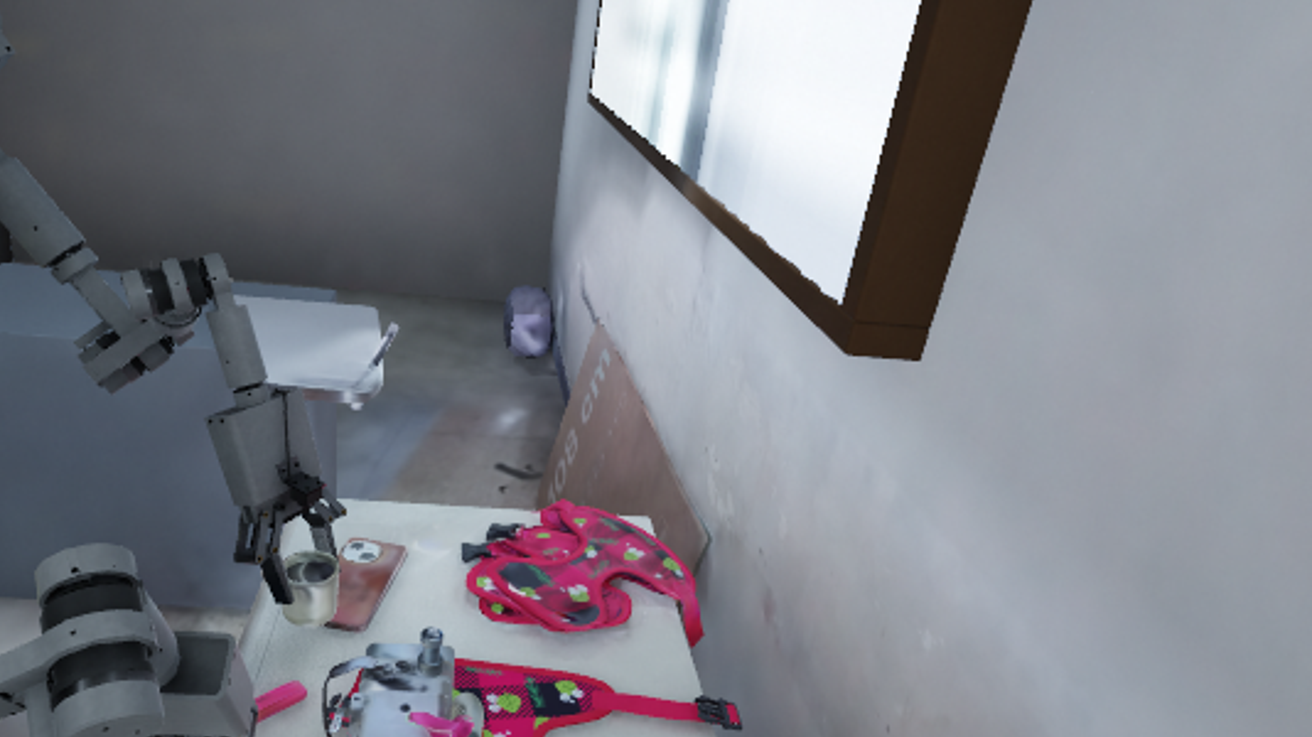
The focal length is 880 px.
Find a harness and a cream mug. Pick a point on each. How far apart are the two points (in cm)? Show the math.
Harness: at (556, 546), depth ≈ 113.3 cm
Cream mug: at (313, 595), depth ≈ 90.5 cm
Offset across the image ≈ 25.7 cm
Depth offset = 113.3 - 90.5 = 22.8 cm
Straight-line distance = sqrt(offset across the image^2 + depth offset^2) = sqrt(25.7^2 + 22.8^2) = 34.4 cm
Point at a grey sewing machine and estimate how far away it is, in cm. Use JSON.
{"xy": [391, 733], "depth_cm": 55.8}
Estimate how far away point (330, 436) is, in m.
2.36
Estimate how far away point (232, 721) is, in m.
0.59
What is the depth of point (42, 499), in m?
1.99
